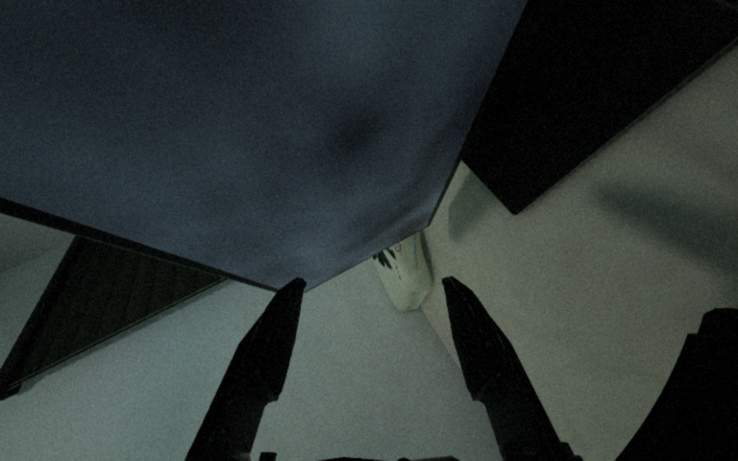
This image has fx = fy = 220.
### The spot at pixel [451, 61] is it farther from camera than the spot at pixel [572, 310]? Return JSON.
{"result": false}

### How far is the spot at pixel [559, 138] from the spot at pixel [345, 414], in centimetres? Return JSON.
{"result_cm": 92.1}

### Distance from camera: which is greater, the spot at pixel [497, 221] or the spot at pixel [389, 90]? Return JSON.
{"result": "spot at pixel [497, 221]"}

